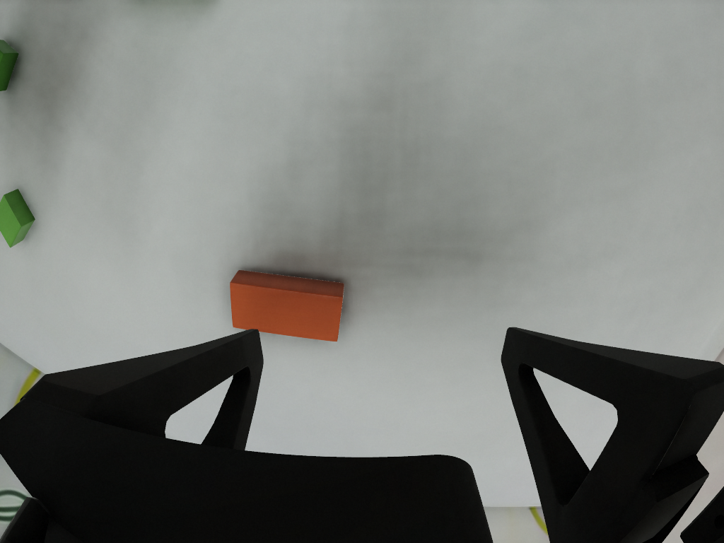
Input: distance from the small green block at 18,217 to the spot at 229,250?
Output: 16.3cm
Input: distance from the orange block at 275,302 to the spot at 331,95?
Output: 10.4cm
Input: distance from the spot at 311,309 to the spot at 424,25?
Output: 14.7cm
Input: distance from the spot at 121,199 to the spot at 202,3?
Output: 11.3cm
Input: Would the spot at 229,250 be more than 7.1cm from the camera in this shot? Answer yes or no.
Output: yes
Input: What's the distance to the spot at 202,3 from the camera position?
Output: 11.7cm
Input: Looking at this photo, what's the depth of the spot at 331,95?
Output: 14.0cm
